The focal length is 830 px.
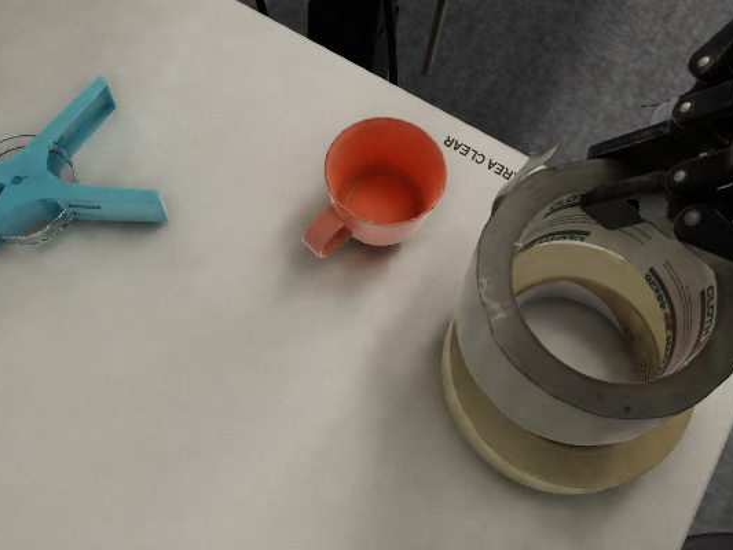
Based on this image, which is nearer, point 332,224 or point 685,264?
point 685,264

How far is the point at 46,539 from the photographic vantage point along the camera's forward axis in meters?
0.364

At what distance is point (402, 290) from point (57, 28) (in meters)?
0.240

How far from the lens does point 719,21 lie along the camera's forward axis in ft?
4.603

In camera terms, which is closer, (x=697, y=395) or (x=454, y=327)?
(x=697, y=395)

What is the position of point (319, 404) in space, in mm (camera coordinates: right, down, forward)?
(-22, 61, 392)

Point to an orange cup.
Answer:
[391,194]

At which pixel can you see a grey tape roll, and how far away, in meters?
[482, 315], 0.301 meters

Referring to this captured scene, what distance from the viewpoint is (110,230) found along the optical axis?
1.366ft

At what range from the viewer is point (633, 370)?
0.408m

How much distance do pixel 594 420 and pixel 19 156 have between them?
293 mm

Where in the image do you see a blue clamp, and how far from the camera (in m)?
(33, 186), 0.397 m

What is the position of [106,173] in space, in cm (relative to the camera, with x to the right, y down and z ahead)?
(-13.4, -5.2, 42.7)

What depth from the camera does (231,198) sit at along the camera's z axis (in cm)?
42.6

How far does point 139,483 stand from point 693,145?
273 mm

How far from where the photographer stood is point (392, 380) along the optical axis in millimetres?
398

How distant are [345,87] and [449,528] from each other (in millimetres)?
236

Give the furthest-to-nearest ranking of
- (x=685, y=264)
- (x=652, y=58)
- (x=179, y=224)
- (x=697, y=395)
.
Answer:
(x=652, y=58), (x=179, y=224), (x=685, y=264), (x=697, y=395)

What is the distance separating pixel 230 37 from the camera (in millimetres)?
461

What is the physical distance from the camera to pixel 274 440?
385 mm
